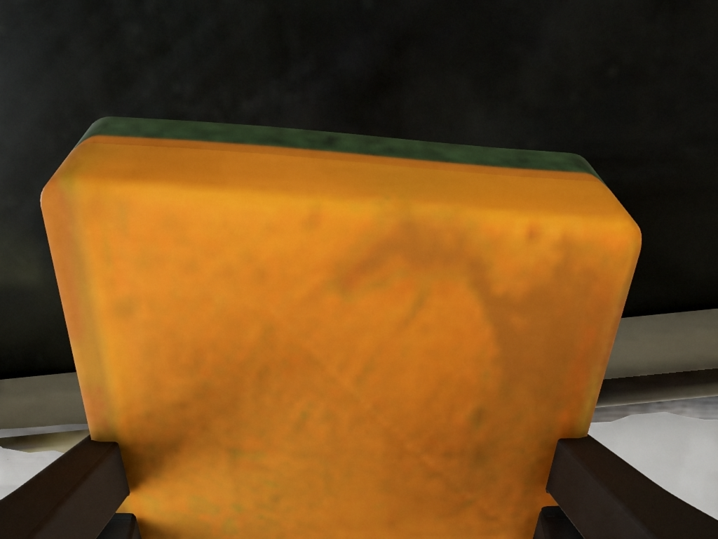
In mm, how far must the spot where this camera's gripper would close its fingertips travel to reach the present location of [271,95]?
83

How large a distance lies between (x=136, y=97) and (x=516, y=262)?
11.3cm

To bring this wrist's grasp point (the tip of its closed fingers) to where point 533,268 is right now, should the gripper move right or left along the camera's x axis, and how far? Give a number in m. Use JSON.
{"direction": "right", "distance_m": 0.024}

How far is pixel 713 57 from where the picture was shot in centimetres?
16.0

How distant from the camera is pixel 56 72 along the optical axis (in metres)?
0.157

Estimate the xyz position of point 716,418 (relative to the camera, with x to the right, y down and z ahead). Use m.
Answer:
(0.083, 0.035, 0.161)

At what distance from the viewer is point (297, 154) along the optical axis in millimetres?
86

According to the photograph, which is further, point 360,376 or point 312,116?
point 312,116

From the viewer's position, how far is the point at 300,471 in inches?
3.86

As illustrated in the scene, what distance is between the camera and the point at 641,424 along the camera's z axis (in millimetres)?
200

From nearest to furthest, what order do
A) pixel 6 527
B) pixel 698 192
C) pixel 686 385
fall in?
1. pixel 6 527
2. pixel 686 385
3. pixel 698 192

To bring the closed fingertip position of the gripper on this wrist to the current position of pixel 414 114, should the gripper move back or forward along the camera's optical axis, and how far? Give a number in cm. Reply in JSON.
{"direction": "forward", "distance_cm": 4.9}

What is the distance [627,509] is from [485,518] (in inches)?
1.28

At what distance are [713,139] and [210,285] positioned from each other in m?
0.142

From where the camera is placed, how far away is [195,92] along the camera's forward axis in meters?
0.160

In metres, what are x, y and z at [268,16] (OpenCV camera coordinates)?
(-0.020, -0.056, 0.152)

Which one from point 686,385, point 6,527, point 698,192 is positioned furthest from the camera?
point 698,192

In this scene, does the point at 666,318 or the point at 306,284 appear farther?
the point at 666,318

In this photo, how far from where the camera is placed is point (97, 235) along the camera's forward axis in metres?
0.077

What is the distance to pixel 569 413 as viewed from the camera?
0.094 metres

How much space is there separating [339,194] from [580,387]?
0.042 m

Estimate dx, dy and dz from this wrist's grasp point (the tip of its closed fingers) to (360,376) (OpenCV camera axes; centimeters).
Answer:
(0.3, -1.3, -2.7)

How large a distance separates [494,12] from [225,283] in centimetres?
10.3

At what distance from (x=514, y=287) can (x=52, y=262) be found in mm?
143

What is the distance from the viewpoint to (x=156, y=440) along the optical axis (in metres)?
0.094

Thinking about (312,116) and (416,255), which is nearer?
(416,255)

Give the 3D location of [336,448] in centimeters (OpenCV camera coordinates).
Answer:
(-0.3, 2.5, 9.6)
